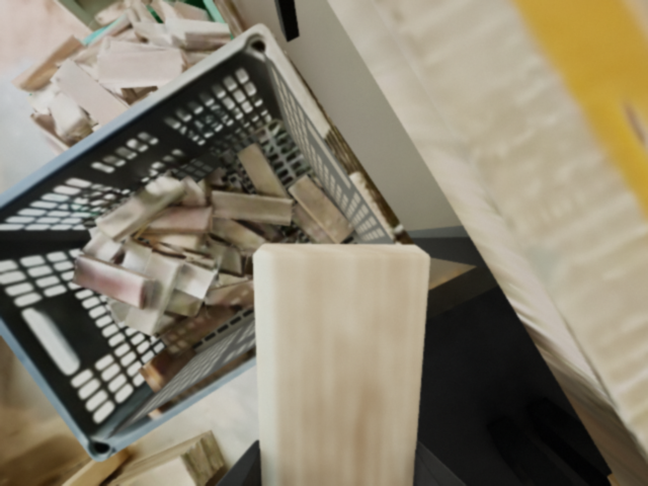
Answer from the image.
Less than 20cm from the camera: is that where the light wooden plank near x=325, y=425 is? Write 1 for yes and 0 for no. 1
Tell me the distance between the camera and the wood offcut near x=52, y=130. 55.1cm from the camera.
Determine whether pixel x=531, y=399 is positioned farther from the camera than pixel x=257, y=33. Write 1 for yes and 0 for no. 1
